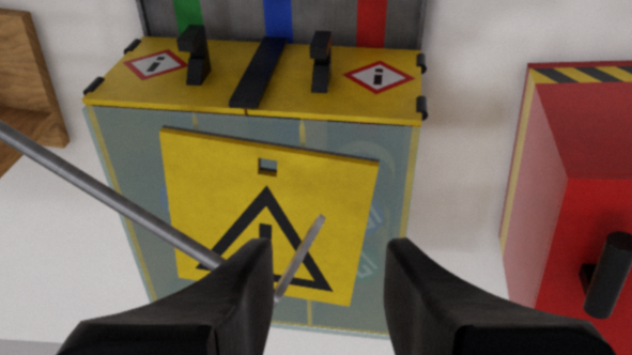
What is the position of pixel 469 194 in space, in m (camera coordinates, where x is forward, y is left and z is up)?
(0.367, -0.109, -0.012)

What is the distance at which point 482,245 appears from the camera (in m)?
0.39

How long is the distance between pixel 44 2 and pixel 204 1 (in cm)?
10.4

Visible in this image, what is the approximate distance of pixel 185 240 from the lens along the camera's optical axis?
188 mm

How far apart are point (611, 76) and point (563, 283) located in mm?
116

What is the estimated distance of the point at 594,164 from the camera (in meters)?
0.22

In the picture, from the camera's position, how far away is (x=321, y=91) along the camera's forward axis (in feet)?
0.85

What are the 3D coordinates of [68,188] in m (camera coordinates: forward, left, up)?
(0.422, 0.198, -0.010)

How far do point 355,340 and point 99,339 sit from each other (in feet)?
1.46

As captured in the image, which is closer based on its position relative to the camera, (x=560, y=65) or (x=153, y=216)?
(x=153, y=216)

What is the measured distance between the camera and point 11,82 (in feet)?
1.16

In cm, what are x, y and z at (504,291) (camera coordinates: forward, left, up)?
(42.1, -15.5, -9.4)

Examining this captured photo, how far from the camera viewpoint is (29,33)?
0.33m

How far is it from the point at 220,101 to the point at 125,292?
313 mm

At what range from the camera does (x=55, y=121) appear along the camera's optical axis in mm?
369

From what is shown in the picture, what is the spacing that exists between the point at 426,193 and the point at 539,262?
0.12 m

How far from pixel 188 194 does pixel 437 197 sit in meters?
0.18

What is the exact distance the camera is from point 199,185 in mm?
270

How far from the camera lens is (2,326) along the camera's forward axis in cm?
56.6
